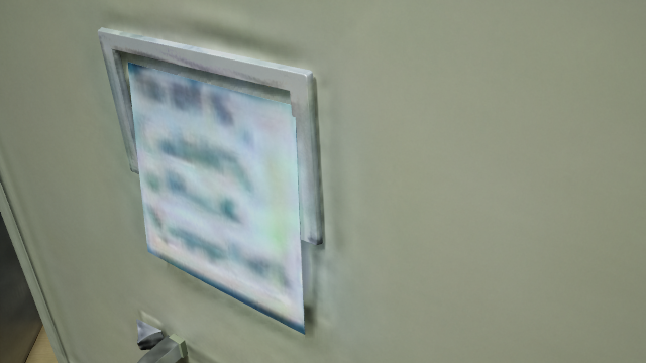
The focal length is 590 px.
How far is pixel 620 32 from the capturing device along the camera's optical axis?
10.5 centimetres

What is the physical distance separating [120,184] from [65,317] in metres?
0.15

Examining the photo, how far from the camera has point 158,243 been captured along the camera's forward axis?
22.2 cm

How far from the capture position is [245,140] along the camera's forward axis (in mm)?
172

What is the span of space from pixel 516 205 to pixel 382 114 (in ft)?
0.12

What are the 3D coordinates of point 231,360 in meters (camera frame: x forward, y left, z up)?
(0.246, 0.038, -0.075)

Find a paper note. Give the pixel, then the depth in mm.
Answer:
[218, 170], 184 mm

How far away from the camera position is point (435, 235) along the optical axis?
0.493ft

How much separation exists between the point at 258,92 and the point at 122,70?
60mm

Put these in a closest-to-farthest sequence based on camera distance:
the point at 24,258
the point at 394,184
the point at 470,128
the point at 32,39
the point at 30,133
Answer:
1. the point at 470,128
2. the point at 394,184
3. the point at 32,39
4. the point at 30,133
5. the point at 24,258

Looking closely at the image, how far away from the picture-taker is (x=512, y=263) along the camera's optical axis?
14.0 centimetres

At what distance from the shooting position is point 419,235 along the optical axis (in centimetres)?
15.4

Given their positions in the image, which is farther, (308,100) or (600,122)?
(308,100)

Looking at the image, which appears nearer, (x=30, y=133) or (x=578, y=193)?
(x=578, y=193)

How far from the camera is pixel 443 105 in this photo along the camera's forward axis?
0.13 m

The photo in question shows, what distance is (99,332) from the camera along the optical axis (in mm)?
325

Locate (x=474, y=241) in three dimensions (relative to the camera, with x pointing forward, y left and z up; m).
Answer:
(0.144, -0.037, -0.015)
